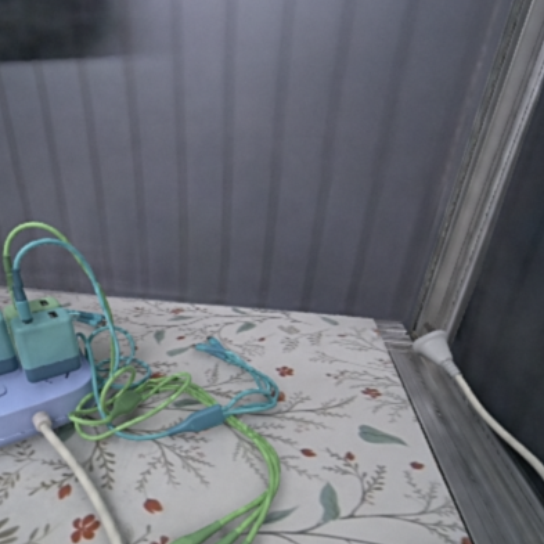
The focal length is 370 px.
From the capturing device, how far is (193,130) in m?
0.454

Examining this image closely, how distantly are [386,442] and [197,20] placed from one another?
435 millimetres

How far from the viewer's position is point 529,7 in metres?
0.390

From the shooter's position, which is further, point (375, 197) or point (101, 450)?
point (375, 197)

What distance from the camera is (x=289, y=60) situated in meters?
0.435

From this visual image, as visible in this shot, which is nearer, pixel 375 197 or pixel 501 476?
pixel 501 476

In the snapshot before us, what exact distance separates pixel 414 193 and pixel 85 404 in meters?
0.400

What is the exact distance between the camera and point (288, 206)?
0.474 m

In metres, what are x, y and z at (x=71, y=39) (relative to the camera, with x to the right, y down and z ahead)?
(-0.232, -0.245, 0.430)

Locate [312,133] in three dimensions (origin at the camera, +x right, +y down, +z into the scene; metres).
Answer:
(0.029, -0.134, 0.452)

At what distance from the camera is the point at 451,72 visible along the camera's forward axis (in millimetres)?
434

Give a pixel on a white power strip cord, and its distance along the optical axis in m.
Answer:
(421, 346), 0.407 m

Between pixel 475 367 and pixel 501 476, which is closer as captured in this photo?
pixel 501 476

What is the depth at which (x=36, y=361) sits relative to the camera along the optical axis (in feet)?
0.747

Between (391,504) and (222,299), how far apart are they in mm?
341

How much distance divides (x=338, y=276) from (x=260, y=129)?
0.192m

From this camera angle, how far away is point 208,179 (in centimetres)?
46.8

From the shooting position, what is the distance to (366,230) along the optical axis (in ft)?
1.564
